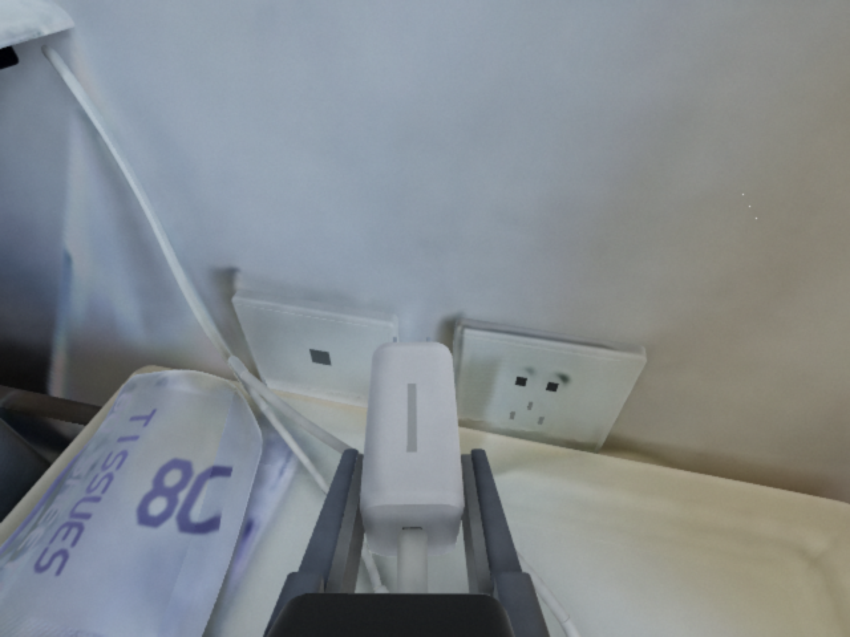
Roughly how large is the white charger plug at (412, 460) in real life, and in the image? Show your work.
Real size ≈ 5.4 cm
Endpoints: (412, 342), (412, 527)
Apparent size = 527 - 342 = 185 px
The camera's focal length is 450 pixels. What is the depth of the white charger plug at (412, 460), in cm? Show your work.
Distance from the camera = focal length × real size / apparent size = 450 × 5.4 / 185 = 13.1 cm
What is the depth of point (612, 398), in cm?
21.5
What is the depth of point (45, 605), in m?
0.154
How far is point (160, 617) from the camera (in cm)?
15.7
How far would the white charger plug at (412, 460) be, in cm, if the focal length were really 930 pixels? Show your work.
Distance from the camera = focal length × real size / apparent size = 930 × 5.4 / 185 = 27.1 cm
